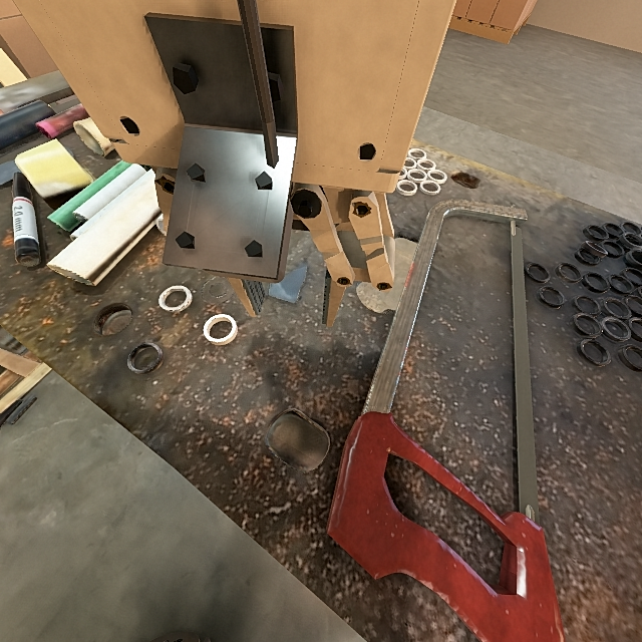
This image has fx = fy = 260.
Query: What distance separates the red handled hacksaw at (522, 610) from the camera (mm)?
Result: approx. 136 millimeters
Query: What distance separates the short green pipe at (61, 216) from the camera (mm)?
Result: approx. 257 millimeters
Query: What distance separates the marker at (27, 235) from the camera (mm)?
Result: approx. 247 millimeters
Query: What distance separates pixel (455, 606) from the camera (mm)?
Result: approx. 136 millimeters
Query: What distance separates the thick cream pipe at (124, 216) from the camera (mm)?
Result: approx. 243 millimeters
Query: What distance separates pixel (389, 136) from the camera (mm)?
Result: approx. 60 millimeters
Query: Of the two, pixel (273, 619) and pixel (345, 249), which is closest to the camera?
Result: pixel (345, 249)
